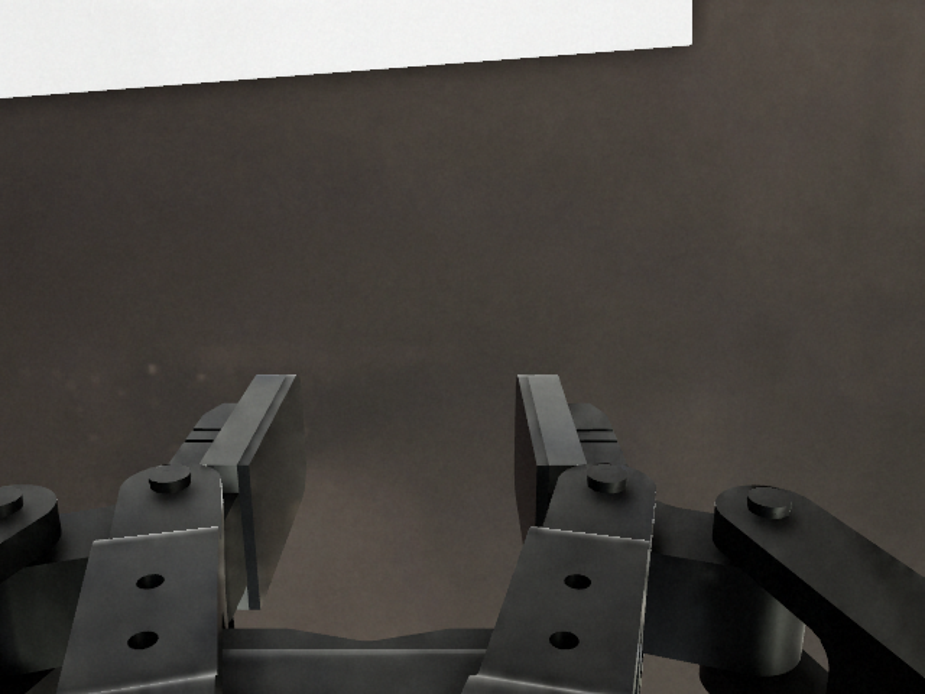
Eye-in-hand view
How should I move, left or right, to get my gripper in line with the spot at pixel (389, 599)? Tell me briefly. That's left.
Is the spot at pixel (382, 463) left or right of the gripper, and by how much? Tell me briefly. Approximately 0.023 m to the left.
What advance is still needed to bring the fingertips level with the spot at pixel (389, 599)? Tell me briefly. Close to 0.194 m.
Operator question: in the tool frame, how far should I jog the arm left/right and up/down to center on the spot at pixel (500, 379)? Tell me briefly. Move 0.024 m to the right and 0.063 m down.
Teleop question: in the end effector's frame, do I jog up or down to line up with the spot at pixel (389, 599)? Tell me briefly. It's down.
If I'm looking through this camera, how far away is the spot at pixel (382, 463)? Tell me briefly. I'd estimate 0.373 m.
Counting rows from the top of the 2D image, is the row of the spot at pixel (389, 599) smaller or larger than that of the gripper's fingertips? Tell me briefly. The row number is larger for the spot at pixel (389, 599).
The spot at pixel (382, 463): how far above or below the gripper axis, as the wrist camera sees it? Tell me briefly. 0.098 m down in the wrist view.
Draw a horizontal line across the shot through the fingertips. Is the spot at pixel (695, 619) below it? Yes.
